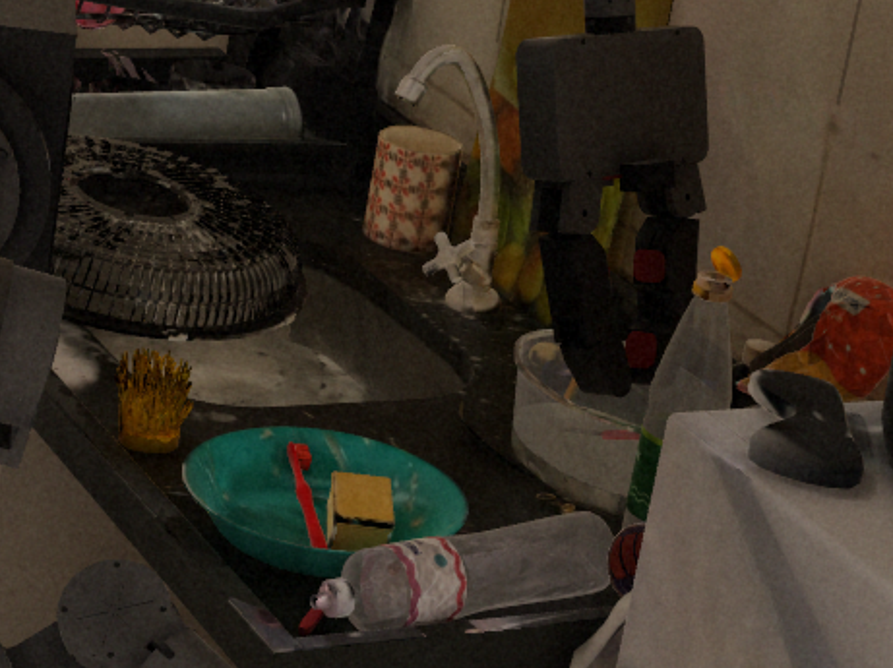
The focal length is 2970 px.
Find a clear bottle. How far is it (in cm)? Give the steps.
Position in the image: (374, 576)
Opposite edges: (472, 532), (485, 609)
Apparent size = sqrt((485 - 472)^2 + (609 - 532)^2) = 78 px
True size ≈ 5.8 cm
Depth = focal length * true size / apparent size = 2970 * 5.8 / 78 = 220.8 cm
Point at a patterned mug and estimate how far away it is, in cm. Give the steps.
Position in the image: (411, 163)
Opposite edges: (372, 181), (454, 195)
Apparent size = sqrt((454 - 372)^2 + (195 - 181)^2) = 83 px
True size ≈ 8.2 cm
Depth = focal length * true size / apparent size = 2970 * 8.2 / 83 = 293.4 cm
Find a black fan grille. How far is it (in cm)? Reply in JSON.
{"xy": [153, 272], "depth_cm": 260.8}
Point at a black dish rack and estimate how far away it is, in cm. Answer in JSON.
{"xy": [310, 0], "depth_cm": 297.6}
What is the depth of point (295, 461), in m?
2.322
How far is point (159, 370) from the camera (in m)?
2.437
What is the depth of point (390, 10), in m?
3.049
